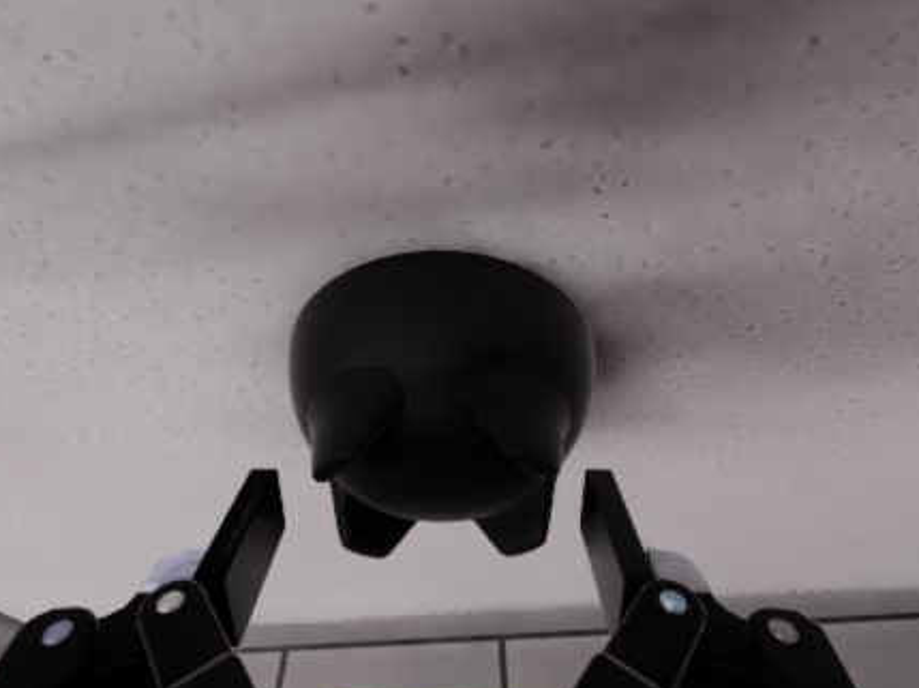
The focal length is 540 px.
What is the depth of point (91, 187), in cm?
16.6
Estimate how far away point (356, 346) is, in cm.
16.9
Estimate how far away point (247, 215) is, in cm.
17.3
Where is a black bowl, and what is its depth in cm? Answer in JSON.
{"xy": [386, 352], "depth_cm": 16.5}
